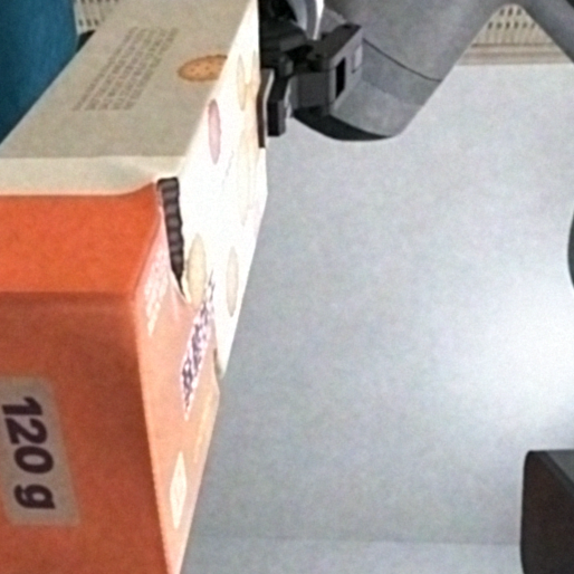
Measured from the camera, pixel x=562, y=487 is 5 inches away.
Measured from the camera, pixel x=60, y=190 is 9 inches away.
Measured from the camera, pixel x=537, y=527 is 6 inches away.
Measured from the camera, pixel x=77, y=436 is 8 inches away.
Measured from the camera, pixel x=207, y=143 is 10 inches away.
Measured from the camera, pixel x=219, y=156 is 11 inches away.
